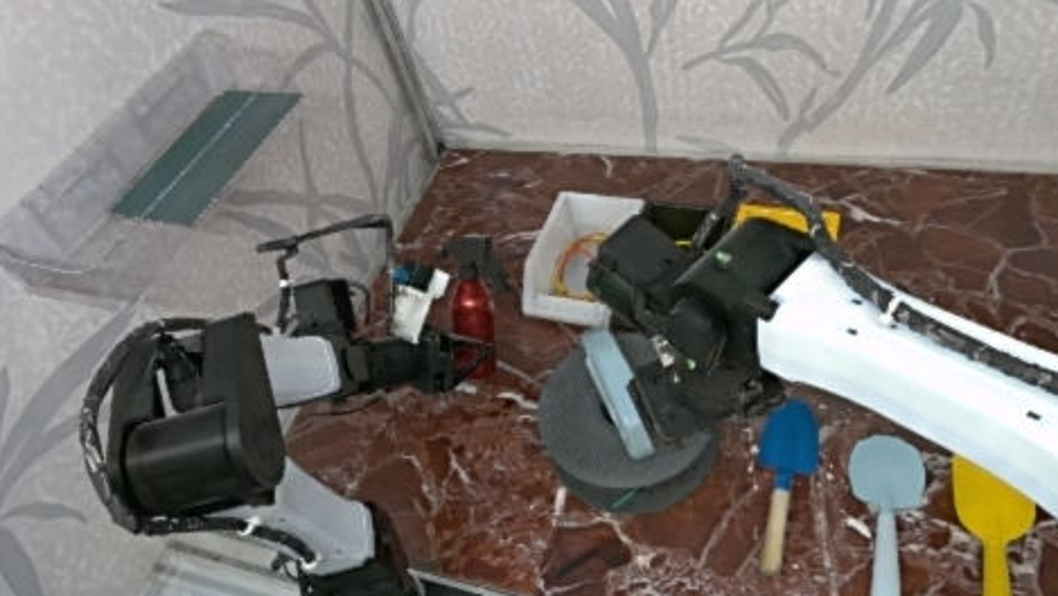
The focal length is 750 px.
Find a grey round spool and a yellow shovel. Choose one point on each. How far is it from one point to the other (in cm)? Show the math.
Grey round spool: at (592, 441), depth ≈ 80.8 cm
Yellow shovel: at (995, 515), depth ≈ 73.0 cm
Gap across the image ≈ 39.3 cm
Depth gap = 80.8 - 73.0 = 7.8 cm
Total distance = √(gap across the image² + depth gap²) = √(39.3² + 7.8²) = 40.1 cm
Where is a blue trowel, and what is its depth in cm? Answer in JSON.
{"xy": [792, 434], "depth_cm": 83.4}
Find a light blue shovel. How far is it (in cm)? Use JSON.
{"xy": [878, 481], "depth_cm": 78.5}
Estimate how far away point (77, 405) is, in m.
0.782
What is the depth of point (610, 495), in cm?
83.5
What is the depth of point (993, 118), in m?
1.003
